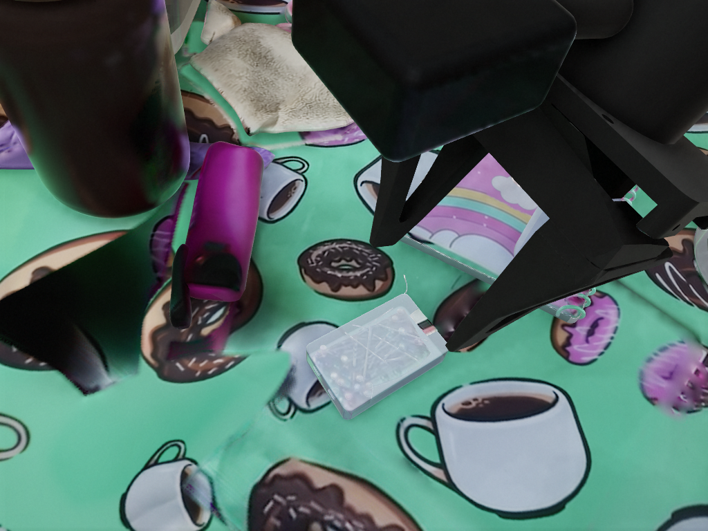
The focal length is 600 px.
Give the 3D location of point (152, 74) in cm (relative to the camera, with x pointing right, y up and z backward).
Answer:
(-8.4, 8.0, -25.2)

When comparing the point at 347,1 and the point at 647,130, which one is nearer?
the point at 347,1

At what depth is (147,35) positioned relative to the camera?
23.8cm

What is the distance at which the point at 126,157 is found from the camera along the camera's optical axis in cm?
27.3

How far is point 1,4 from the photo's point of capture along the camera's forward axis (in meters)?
0.210

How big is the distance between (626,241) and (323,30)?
94mm

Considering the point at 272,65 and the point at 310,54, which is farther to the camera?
the point at 272,65

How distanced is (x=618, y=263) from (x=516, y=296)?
0.032 meters

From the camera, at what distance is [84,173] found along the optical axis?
0.899 ft

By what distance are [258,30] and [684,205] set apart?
1.032 feet

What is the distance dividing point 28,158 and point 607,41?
0.967ft

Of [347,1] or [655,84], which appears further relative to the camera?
[655,84]

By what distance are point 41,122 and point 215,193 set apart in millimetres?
85

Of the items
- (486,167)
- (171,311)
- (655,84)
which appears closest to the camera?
(655,84)

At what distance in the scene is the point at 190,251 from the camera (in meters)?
0.286

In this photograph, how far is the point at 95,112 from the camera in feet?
0.805

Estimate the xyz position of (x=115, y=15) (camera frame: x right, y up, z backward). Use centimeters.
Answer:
(-8.8, 9.2, -22.2)

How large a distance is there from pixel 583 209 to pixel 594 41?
44 mm

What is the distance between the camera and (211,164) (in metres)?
0.315

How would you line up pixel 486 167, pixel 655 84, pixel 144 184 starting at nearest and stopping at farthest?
pixel 655 84 < pixel 144 184 < pixel 486 167

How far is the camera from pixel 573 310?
301 millimetres

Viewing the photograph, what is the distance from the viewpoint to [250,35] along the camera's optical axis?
1.267 ft

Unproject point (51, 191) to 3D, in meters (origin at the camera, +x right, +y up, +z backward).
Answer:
(-0.149, 0.037, -0.297)
